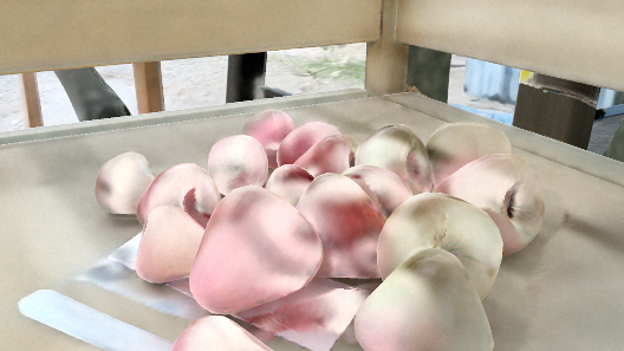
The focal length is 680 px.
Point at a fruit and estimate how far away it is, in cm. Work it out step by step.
Location: (167, 226)
Edge pixels: (155, 282), (180, 209)
Apparent span = √((180 − 155)² + (282 − 209)²) = 77 px
True span ≈ 2.8 cm
Distance from the camera = focal length × true span / apparent span = 680 × 2.8 / 77 = 24.7 cm
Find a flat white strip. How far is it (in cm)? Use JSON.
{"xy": [52, 312], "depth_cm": 23.4}
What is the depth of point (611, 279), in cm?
25.9
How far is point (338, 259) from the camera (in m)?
0.242
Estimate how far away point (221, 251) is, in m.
0.225
